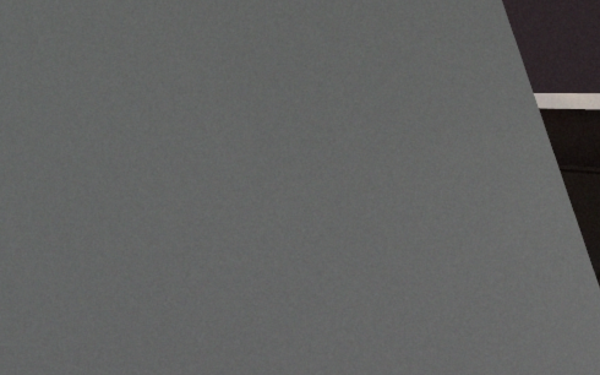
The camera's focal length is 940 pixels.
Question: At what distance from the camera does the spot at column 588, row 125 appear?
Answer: 2.42 m.

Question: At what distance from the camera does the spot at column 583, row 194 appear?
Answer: 2.12 m.

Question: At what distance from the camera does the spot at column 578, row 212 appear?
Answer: 2.07 m.

